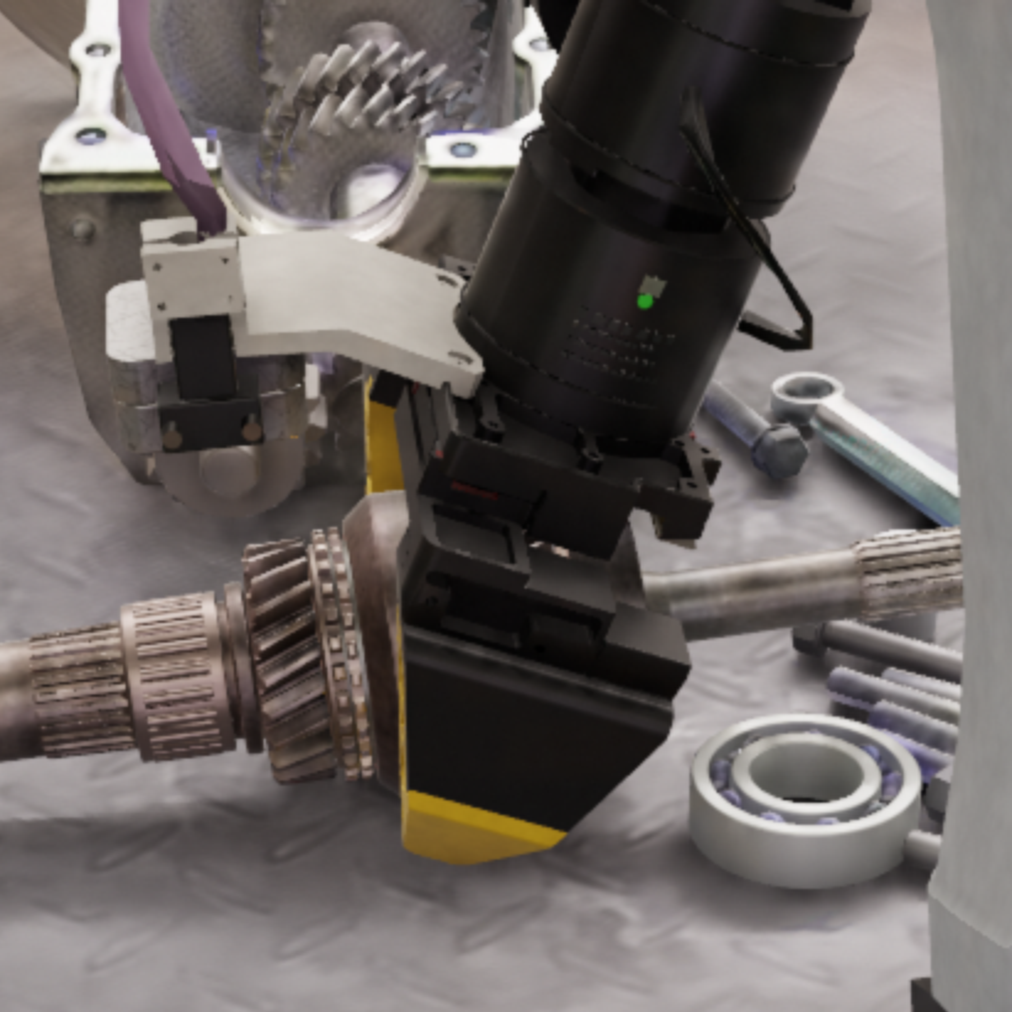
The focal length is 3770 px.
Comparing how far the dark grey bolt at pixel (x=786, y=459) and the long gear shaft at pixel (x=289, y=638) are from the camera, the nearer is the long gear shaft.
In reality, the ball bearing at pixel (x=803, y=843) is 5.1 cm wide.
